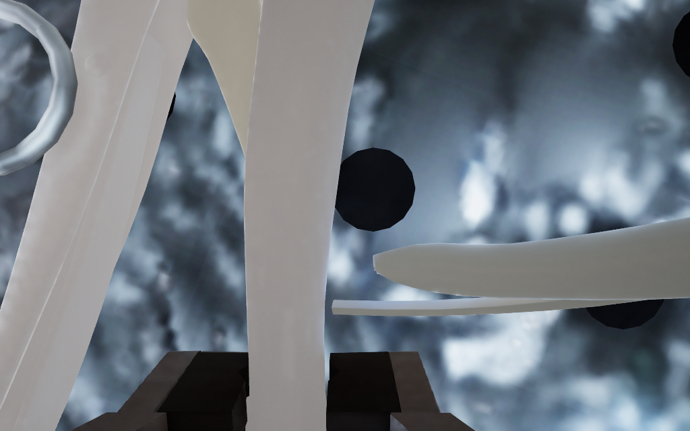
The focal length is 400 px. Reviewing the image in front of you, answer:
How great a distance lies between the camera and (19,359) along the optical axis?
0.188ft

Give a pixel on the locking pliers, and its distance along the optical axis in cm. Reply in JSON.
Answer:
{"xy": [563, 277], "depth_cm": 6.0}

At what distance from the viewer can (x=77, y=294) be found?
6.1 cm

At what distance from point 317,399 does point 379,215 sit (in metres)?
0.078

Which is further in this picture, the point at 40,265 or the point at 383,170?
the point at 383,170

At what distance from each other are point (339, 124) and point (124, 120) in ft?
0.112

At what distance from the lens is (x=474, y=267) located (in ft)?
0.200

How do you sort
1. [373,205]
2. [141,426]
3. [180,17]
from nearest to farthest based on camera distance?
[141,426], [180,17], [373,205]

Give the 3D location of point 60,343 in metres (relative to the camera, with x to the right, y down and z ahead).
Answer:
(-0.044, 0.020, 0.061)

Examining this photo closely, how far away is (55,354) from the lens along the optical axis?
0.199 ft

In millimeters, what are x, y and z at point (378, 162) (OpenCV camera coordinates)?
(11, -17, 131)

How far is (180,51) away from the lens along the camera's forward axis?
0.073 metres

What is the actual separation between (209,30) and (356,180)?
0.240 ft

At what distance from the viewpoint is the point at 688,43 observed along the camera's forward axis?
0.430 feet

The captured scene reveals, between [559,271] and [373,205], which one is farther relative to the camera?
[373,205]

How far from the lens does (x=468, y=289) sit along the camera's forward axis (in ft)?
0.198

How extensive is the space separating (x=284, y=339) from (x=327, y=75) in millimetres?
39

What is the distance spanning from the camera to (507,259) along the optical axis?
0.203 feet
